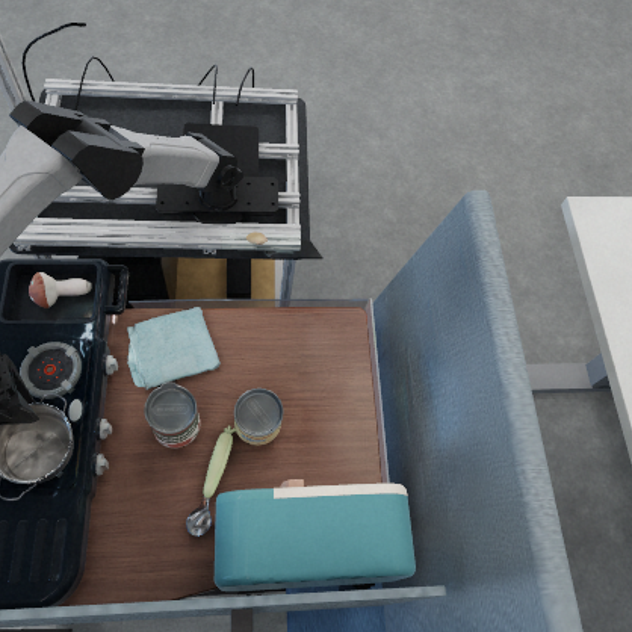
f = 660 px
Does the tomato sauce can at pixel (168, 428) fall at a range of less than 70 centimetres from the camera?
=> no
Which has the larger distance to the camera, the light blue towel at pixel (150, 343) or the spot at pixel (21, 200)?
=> the light blue towel at pixel (150, 343)
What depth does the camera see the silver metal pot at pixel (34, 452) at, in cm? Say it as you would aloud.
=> eighty-six centimetres
